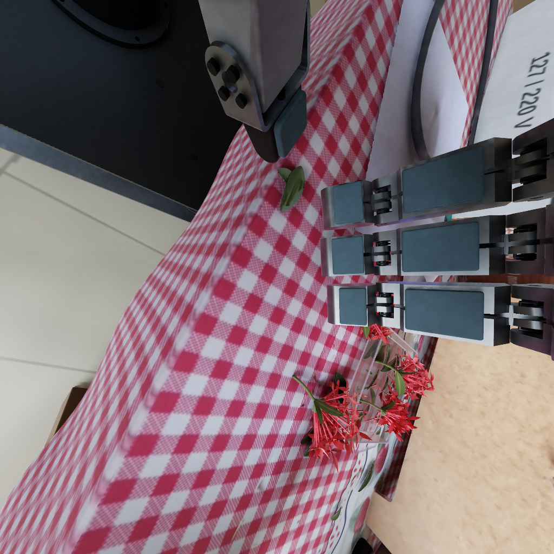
The depth of the black cable seen at column 416, row 120 exceeds that of the green leaf seen at column 290, row 191 by 7 centimeters.
Judging by eye, the red flower sprig seen at column 327, row 407 is 16 centimeters from the camera.
The vector from the red flower sprig seen at column 327, row 407 to point column 490, row 107 has a length of 51 centimeters.
